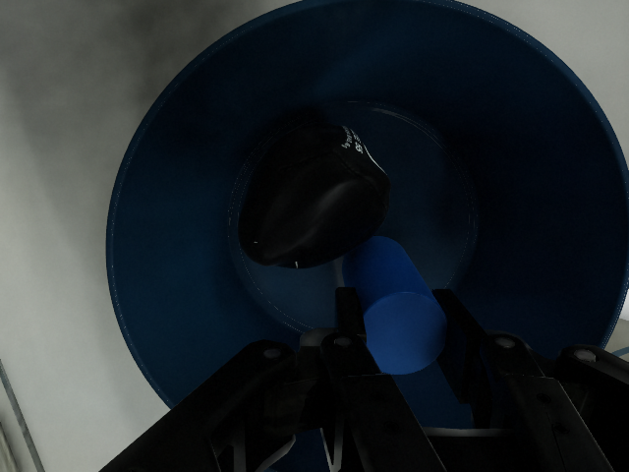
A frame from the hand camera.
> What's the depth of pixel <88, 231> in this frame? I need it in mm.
222 mm
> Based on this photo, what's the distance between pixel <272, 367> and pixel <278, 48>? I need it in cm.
9.9 cm
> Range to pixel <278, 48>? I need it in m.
0.150 m
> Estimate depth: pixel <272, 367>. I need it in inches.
4.3 in
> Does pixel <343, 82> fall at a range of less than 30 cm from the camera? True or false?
True
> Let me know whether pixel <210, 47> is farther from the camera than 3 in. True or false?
True
